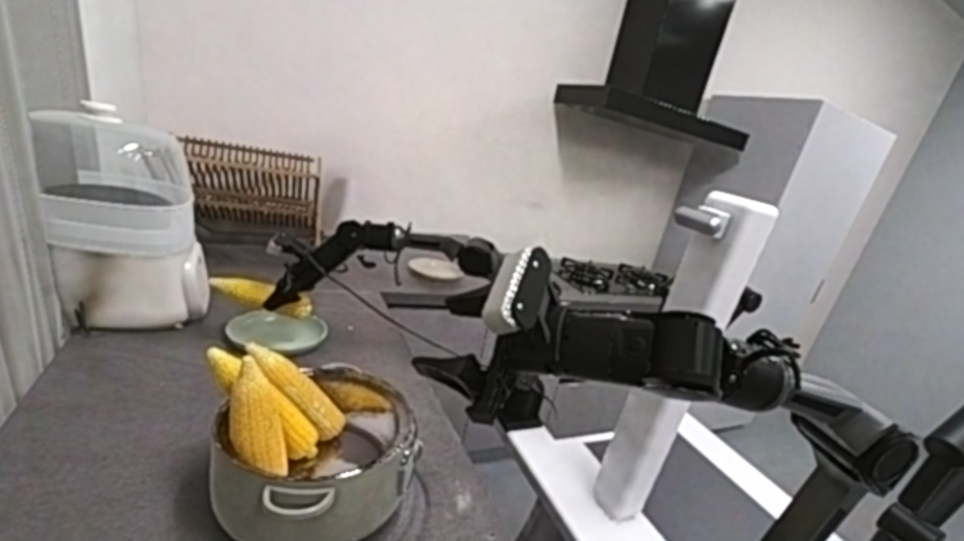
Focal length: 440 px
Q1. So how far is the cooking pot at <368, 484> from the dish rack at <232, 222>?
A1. around 53.7 inches

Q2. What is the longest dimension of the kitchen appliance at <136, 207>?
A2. around 16.5 inches

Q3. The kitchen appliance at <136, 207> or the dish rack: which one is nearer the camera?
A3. the kitchen appliance

